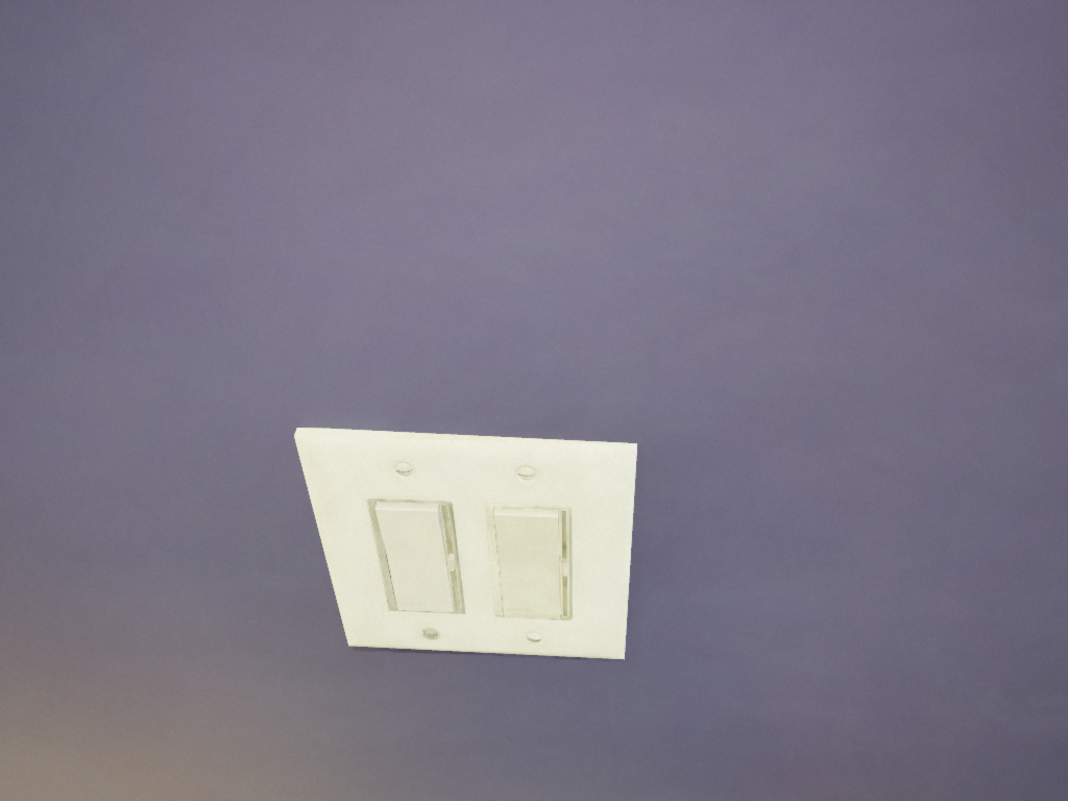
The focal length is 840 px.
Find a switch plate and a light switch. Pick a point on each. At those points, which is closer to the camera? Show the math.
Switch plate: pixel (428, 467), depth ≈ 31.2 cm
Light switch: pixel (532, 589), depth ≈ 34.7 cm
Comparison: 31.2 < 34.7
Closer to the camera: switch plate
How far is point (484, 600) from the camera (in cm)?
35.5
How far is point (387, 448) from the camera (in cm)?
30.9
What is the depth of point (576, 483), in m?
0.310
